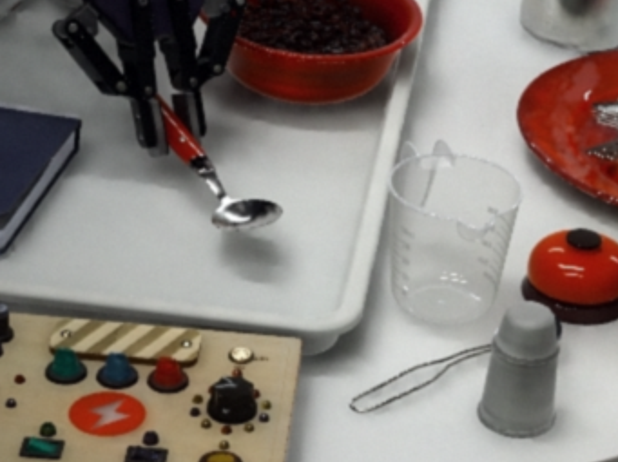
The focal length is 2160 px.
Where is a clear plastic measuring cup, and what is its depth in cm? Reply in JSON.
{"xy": [450, 200], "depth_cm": 135.3}
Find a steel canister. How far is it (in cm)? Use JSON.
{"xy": [553, 2], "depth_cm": 166.9}
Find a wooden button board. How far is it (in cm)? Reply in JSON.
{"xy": [151, 461], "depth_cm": 112.2}
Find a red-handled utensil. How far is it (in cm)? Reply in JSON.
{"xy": [225, 216], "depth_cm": 135.4}
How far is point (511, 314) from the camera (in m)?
1.214
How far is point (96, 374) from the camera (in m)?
1.182
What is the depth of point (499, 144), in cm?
153.9
